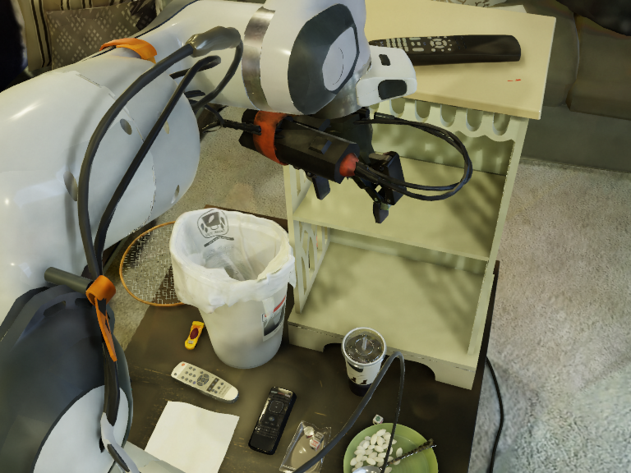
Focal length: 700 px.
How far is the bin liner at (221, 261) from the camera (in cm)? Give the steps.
Physical size ≈ 26.2 cm
Edge pixels: (169, 248), (296, 281)
Size in pixels = √((296 - 169)² + (281 - 248)²) = 131 px
Depth = focal length · physical size / size in pixels = 700 · 26.2 / 131 = 140.0 cm
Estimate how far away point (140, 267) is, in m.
2.269
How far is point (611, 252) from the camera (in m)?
2.262
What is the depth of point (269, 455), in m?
1.419
